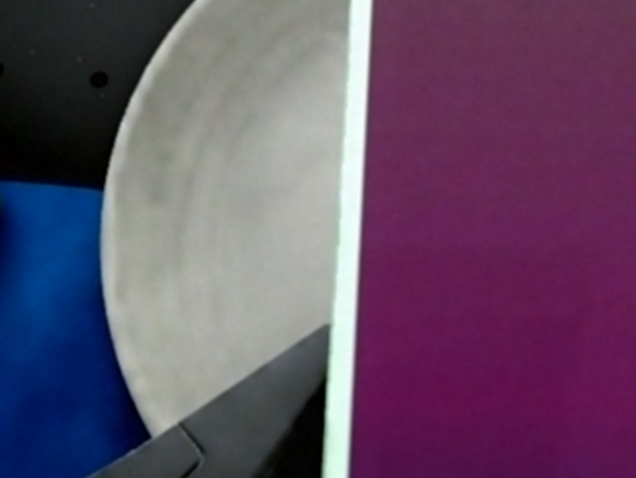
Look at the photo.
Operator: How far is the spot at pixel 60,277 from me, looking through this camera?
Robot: About 22.6 centimetres.
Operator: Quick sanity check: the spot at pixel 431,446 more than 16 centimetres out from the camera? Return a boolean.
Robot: false
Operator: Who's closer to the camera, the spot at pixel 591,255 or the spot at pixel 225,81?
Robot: The spot at pixel 591,255 is nearer.
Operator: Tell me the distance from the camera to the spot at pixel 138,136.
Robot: It's about 21.3 centimetres away.
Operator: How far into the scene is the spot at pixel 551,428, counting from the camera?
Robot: Looks like 7.0 centimetres.
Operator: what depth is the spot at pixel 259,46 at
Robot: Close to 23.6 centimetres.
